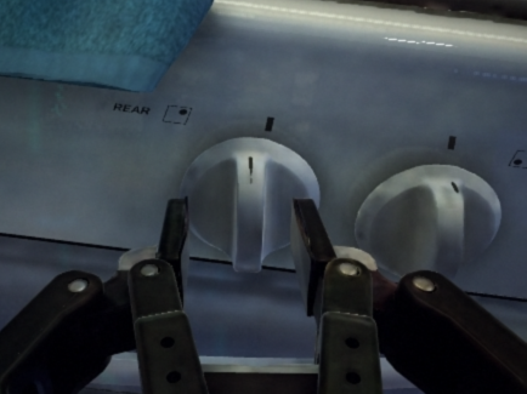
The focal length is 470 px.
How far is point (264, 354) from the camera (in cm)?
27.9
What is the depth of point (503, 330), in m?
0.105
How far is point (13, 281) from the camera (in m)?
0.253
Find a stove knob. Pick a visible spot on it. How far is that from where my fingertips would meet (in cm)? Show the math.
Where the fingertips would meet: pixel (240, 218), depth ≈ 17.2 cm
Stove knob: pixel (434, 221), depth ≈ 17.5 cm
Ahead = object depth − fingertip depth = 17.5 − 17.2 = 0.3 cm
Right of the fingertips ≈ 7.2 cm
Down from the fingertips ≈ 0.1 cm
Distance = √(ahead² + right² + down²) = √(0.3² + 7.2² + 0.1²) = 7.2 cm
